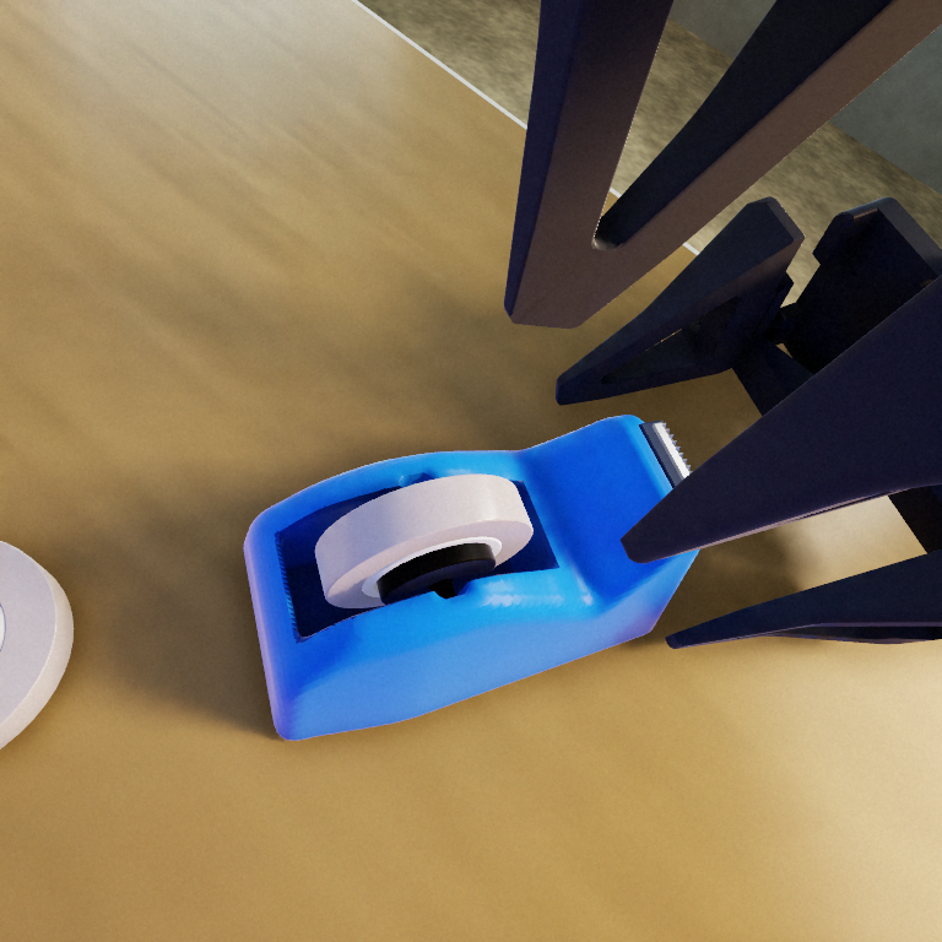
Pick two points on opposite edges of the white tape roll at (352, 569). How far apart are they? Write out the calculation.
Actual span ≈ 4.1 cm
Opposite edges: (319, 572), (521, 501)
Span in pixels = √((521 − 319)² + (572 − 501)²) = 214 px
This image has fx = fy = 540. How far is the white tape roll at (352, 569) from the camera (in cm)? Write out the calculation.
Depth = focal length × actual span ÷ span in pixels = 540 × 4.1 ÷ 214 = 10.3 cm
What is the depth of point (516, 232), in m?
0.07
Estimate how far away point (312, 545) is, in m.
0.12
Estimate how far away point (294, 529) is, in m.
0.11
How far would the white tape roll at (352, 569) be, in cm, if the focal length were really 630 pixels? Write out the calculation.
Depth = focal length × actual span ÷ span in pixels = 630 × 4.1 ÷ 214 = 12.1 cm
